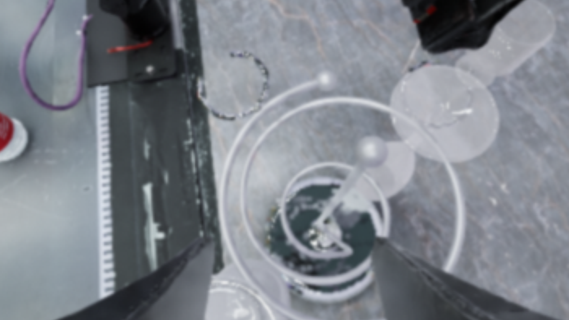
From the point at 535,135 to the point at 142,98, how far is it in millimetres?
551

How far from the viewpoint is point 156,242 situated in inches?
17.26

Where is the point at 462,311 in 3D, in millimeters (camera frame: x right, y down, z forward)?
(37, 31, 74)

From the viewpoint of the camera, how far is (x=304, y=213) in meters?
0.424

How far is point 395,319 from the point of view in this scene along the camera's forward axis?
0.113 metres

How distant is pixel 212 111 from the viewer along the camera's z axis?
0.210 m

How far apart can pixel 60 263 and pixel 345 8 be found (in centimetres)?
53.4

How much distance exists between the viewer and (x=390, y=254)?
11.4 centimetres

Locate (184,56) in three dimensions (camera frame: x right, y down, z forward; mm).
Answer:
(-154, -162, 519)

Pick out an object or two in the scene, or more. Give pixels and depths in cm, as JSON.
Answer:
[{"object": "silver wine glass rack", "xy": [322, 262], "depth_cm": 40.8}, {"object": "water bottle", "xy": [7, 137], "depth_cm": 43.4}, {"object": "clear wine glass", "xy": [460, 125], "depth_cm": 22.2}]

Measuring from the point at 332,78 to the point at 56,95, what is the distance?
1.522 feet

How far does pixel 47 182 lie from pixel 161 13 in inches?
11.12

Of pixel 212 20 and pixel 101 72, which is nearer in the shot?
pixel 101 72

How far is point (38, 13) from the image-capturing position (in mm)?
535

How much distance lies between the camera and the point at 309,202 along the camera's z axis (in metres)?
0.427

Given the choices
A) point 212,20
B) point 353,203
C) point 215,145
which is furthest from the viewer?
point 212,20

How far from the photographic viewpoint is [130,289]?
81 millimetres
